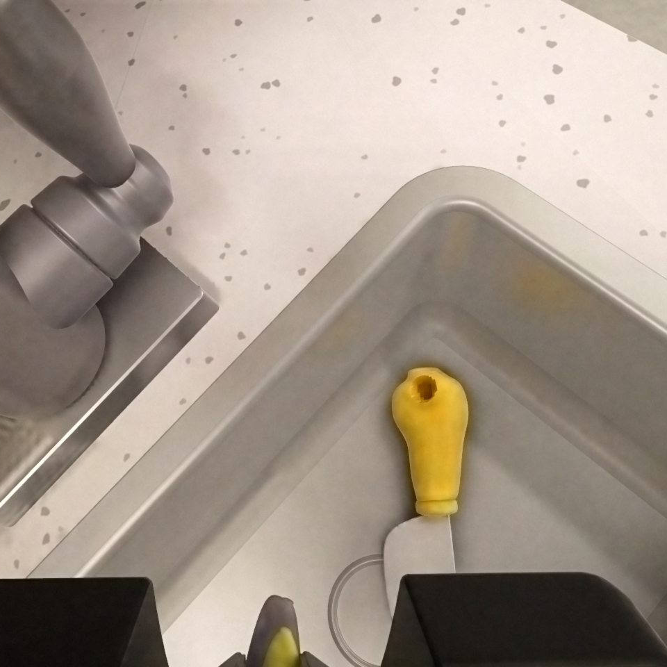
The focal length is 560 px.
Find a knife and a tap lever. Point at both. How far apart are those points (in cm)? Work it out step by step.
Knife: pixel (432, 421), depth ~ 21.0 cm
Tap lever: pixel (78, 112), depth ~ 11.4 cm
Difference across the image ~ 12.2 cm
Depth difference = 21.0 - 11.4 = 9.6 cm
Straight-line distance = sqrt(difference across the image**2 + depth difference**2) = sqrt(12.2**2 + 9.6**2) = 15.5 cm
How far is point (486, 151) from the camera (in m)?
0.18
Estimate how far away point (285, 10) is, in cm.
21.4
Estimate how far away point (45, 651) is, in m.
0.04
